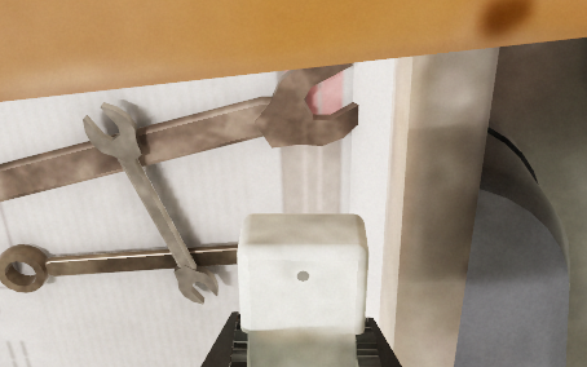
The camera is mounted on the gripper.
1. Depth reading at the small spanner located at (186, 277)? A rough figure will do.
approximately 27 centimetres
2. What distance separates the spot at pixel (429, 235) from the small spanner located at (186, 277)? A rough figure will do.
approximately 12 centimetres
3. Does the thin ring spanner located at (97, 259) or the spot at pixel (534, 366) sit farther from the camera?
the spot at pixel (534, 366)
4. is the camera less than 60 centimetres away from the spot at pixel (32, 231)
yes
